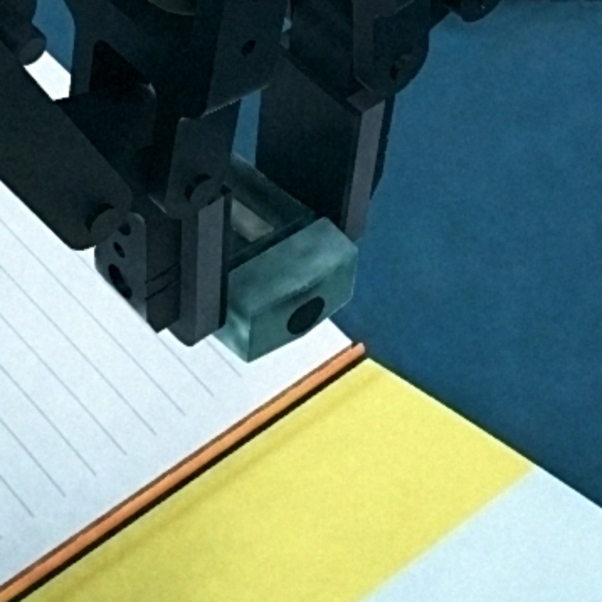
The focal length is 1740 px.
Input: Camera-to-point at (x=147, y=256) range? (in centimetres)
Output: 26.8
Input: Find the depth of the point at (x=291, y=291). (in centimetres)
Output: 28.8
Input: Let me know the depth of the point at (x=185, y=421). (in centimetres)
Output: 37.9
